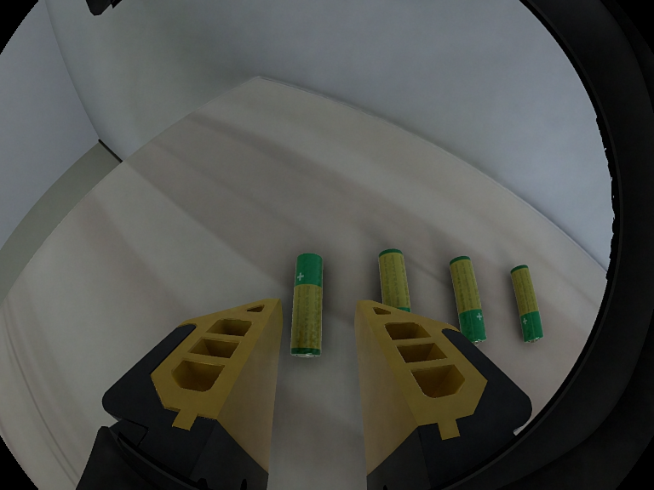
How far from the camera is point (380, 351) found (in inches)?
2.37

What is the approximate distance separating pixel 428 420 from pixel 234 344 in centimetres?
4.9

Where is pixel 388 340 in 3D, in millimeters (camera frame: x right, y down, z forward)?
(16, 25, 63)

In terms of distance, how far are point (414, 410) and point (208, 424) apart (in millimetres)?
35

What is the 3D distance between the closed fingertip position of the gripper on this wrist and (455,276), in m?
0.083

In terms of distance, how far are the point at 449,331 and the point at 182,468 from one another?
0.230 ft

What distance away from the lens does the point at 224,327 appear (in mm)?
74

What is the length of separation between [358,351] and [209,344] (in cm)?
5.3

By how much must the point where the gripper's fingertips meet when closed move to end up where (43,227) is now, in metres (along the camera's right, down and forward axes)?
(-1.711, -0.130, 0.798)

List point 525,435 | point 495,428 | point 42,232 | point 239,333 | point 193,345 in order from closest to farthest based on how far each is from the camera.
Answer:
point 525,435 → point 495,428 → point 193,345 → point 239,333 → point 42,232

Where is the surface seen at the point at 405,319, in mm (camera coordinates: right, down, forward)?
(24, 23, 75)

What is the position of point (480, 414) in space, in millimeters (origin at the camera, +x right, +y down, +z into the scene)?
(27, 30, 34)

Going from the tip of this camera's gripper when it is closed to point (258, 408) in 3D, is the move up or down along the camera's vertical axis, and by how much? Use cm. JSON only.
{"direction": "down", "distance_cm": 2.0}

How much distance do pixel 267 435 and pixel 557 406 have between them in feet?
0.284

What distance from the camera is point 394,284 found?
0.399 ft

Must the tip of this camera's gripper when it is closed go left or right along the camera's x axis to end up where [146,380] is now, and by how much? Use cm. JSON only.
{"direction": "left", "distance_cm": 3.3}

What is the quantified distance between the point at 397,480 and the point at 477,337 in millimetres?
94

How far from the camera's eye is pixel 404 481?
0.110ft

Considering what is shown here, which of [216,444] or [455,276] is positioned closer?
[216,444]

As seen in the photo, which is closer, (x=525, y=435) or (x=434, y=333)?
(x=525, y=435)

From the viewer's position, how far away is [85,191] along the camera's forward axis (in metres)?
1.045

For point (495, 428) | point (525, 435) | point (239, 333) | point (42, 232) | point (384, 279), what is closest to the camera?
point (525, 435)

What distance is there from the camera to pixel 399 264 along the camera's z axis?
12.7 cm

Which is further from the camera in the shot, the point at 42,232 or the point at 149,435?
the point at 42,232

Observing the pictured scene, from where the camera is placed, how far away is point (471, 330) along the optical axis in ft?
0.370

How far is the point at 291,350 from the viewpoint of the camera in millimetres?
106

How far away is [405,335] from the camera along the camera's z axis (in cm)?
7.7
